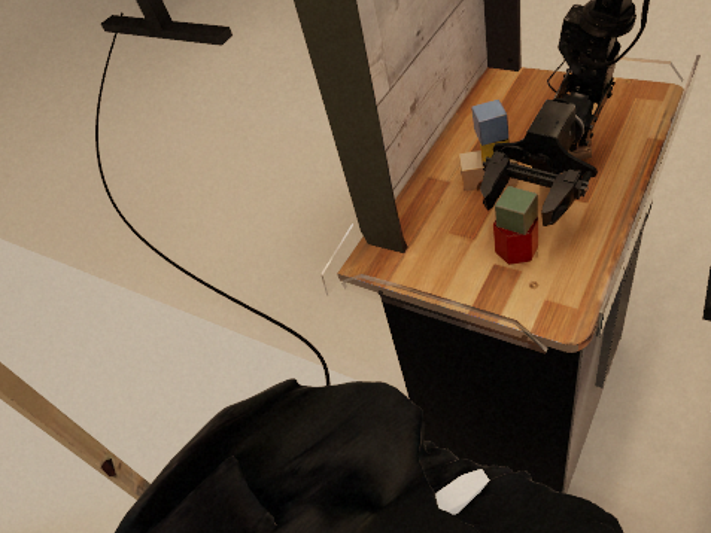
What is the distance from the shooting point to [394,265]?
0.613 metres

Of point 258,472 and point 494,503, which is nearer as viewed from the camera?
point 494,503

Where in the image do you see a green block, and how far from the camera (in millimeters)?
[517,212], 530 millimeters

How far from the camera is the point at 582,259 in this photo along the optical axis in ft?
1.853

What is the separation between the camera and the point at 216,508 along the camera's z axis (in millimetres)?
450

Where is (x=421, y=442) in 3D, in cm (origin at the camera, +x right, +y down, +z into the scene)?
(4.9, 13.1, 44.0)

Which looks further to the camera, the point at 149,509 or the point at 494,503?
the point at 149,509

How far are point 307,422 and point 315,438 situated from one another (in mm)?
18

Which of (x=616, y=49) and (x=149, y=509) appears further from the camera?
(x=616, y=49)

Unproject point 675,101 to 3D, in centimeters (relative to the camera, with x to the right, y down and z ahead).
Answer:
(36.9, -18.9, 68.0)

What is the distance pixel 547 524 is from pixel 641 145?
17.08 inches

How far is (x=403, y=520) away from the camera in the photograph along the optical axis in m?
0.407

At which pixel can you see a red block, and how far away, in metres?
(507, 250), 0.566 metres

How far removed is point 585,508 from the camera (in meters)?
0.411

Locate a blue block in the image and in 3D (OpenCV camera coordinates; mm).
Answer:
(491, 122), at (135, -143, 594)

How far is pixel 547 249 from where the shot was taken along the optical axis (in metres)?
0.582

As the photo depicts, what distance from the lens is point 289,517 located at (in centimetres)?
44.2

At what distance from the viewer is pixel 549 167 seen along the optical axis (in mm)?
560

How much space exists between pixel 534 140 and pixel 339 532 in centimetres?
37.5

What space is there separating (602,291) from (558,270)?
0.150 feet
